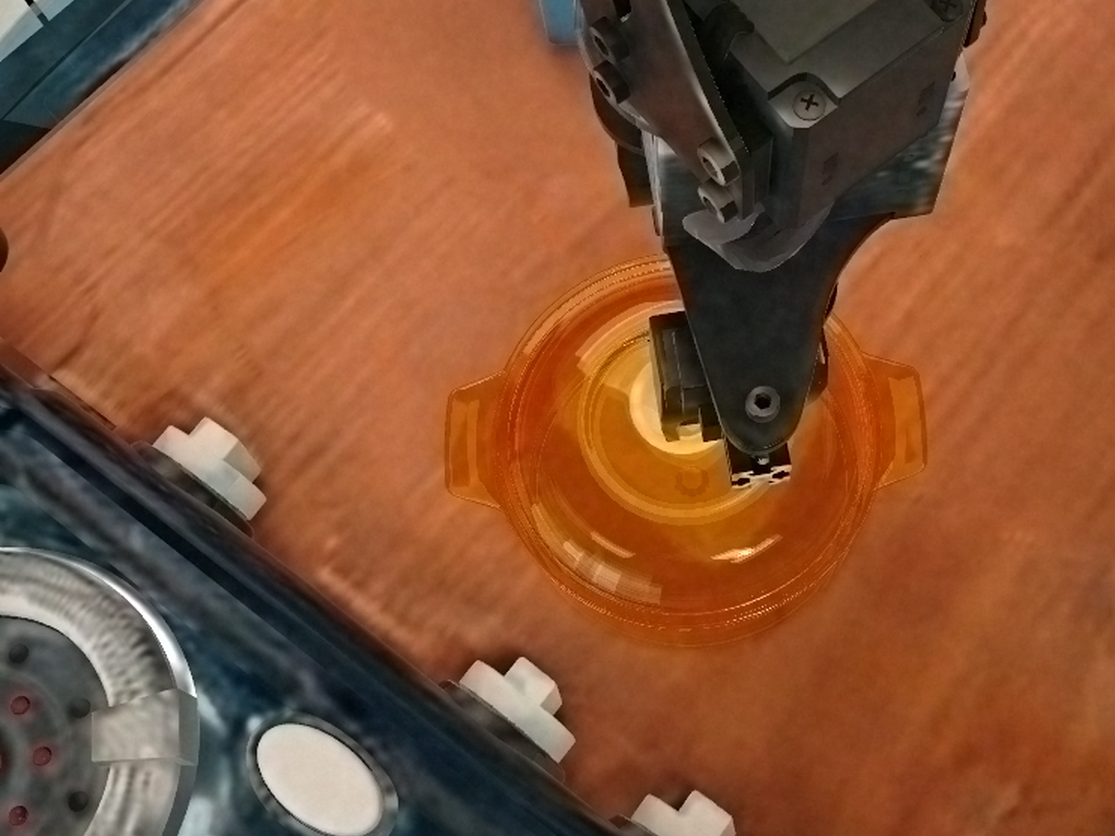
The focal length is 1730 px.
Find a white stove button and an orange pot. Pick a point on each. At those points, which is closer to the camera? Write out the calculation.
White stove button: at (311, 760), depth: about 35.4 cm
Orange pot: at (466, 402), depth: about 39.3 cm
Depths: 35.4 < 39.3
Answer: white stove button
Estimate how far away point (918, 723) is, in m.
0.40
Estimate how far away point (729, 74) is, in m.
0.21
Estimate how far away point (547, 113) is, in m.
0.47
